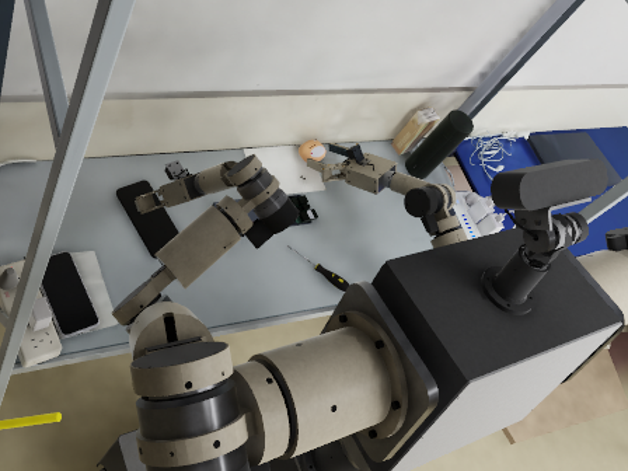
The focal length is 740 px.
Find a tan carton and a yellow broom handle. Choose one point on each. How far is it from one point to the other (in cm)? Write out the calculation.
Tan carton: at (426, 115), depth ≈ 174.5 cm
Yellow broom handle: at (32, 419), depth ≈ 120.1 cm
Difference in the image plane ≈ 91.1 cm
Depth difference = 174.5 - 120.1 = 54.4 cm
Total distance = √(difference in the image plane² + depth difference²) = √(91.1² + 54.4²) = 106.1 cm
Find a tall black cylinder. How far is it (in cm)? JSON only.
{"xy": [428, 152], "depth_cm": 173.6}
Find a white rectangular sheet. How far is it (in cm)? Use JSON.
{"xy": [94, 283], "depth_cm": 133.4}
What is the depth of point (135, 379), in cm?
77.5
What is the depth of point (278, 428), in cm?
79.3
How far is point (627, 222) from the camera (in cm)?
202.7
